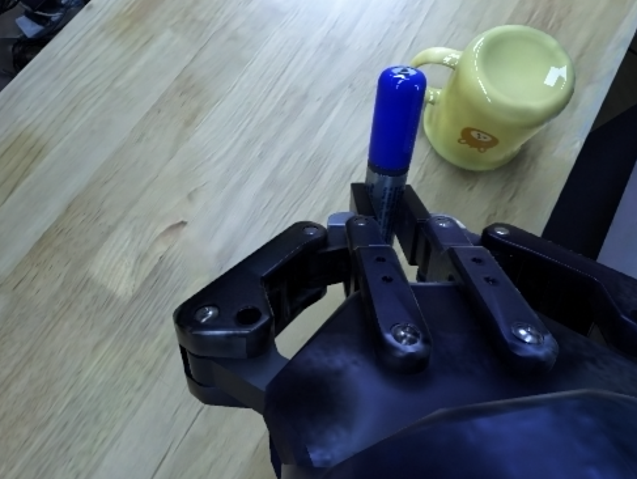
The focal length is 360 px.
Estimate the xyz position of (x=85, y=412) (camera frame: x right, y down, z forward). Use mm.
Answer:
(-182, 132, 291)

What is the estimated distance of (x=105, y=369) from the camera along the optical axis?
0.973 ft

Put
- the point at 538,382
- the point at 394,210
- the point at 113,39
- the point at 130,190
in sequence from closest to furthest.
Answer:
the point at 538,382 → the point at 394,210 → the point at 130,190 → the point at 113,39

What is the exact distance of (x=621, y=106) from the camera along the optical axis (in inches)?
43.64

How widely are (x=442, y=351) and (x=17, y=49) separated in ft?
4.969

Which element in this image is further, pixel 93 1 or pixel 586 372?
pixel 93 1

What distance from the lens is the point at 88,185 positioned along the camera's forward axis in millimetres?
325

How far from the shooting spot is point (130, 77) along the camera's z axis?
34.6cm

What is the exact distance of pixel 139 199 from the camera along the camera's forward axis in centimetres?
32.3

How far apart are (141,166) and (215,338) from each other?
0.298 meters

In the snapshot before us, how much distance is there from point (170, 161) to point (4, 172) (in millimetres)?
154

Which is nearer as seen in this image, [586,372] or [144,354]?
[586,372]

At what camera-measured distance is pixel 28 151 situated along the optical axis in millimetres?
330

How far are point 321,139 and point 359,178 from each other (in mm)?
53

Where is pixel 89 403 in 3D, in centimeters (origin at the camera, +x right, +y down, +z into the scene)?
(-18.0, 12.6, 29.2)

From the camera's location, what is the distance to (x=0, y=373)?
29.5 centimetres

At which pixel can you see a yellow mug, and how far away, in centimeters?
(518,96), 25.4 centimeters

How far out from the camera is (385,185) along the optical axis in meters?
0.147
